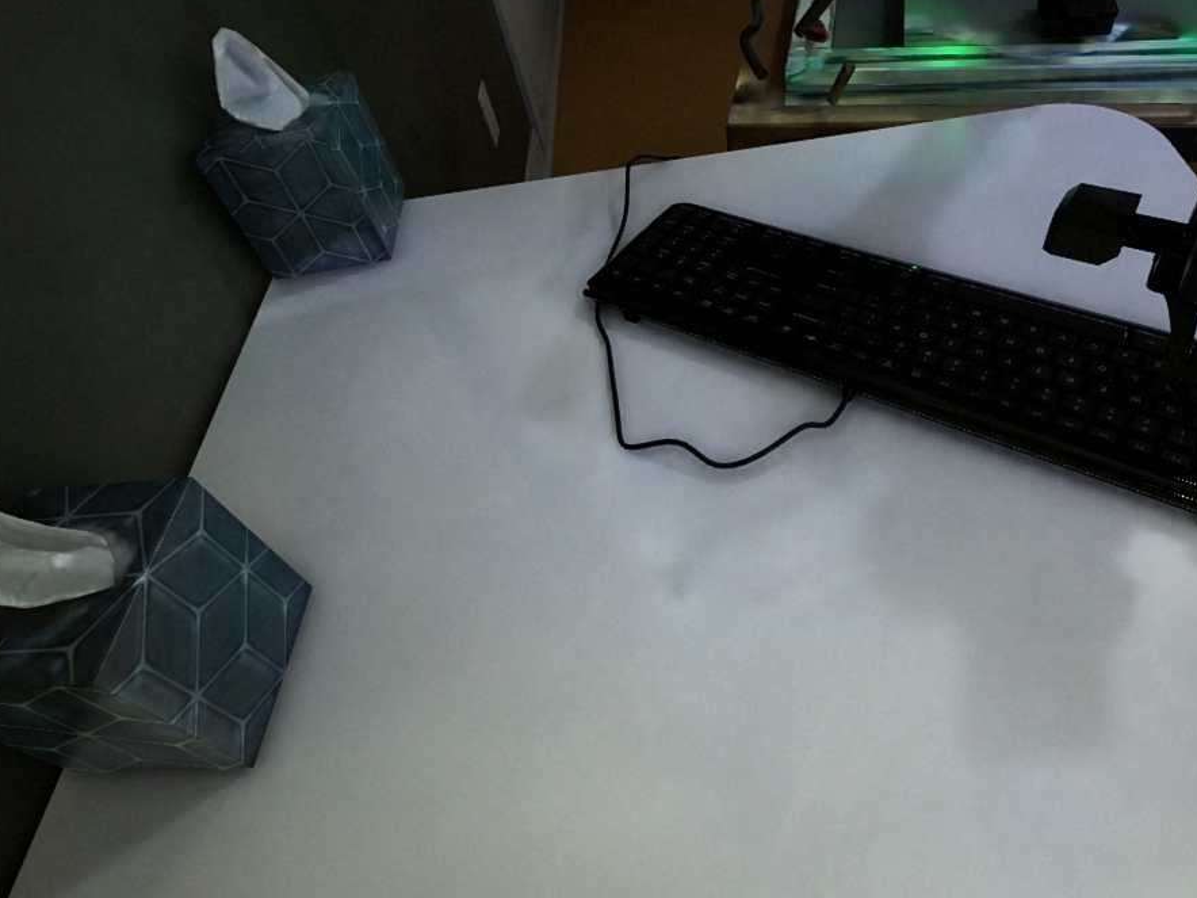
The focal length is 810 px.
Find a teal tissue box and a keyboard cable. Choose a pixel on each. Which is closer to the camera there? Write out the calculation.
Teal tissue box: pixel (306, 178), depth ≈ 66.1 cm
Keyboard cable: pixel (821, 424), depth ≈ 51.9 cm
Compare the depths: 51.9 < 66.1
Answer: keyboard cable
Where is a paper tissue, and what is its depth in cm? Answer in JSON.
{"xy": [87, 564], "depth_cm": 38.5}
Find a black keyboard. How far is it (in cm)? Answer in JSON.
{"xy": [1178, 457], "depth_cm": 45.7}
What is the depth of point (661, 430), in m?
0.559
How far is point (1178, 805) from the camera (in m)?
0.373
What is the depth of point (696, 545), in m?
0.497
